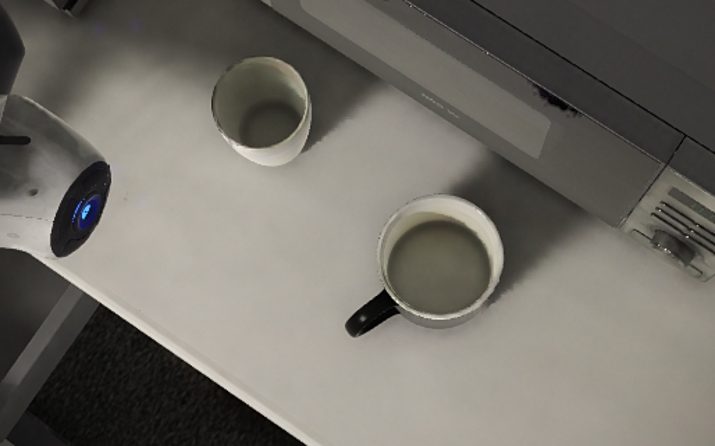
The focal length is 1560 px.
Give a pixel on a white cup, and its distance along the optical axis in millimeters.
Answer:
(277, 106), 1225 millimeters

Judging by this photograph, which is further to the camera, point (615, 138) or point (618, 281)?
point (618, 281)

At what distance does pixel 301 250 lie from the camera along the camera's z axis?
121.2cm

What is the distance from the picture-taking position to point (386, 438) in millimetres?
1185

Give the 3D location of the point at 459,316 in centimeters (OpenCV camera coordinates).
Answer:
(7.3, 6.6, 110.8)

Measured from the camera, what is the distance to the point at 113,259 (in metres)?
1.22

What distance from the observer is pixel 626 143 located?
96.2 cm

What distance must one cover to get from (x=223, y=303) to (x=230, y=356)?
0.04 m

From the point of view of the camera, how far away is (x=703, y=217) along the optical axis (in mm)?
1007

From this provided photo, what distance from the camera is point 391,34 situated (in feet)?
3.52

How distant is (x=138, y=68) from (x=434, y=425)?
1.204 ft

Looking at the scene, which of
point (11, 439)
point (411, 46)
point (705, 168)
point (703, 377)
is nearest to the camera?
point (705, 168)

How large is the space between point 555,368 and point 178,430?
99.1cm

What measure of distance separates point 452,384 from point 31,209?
1.226 feet

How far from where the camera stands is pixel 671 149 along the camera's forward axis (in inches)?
37.61

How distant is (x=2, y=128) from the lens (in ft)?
3.30

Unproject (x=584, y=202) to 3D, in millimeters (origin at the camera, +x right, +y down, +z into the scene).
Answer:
(170, -16, 1170)

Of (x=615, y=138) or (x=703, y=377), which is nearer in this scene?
(x=615, y=138)
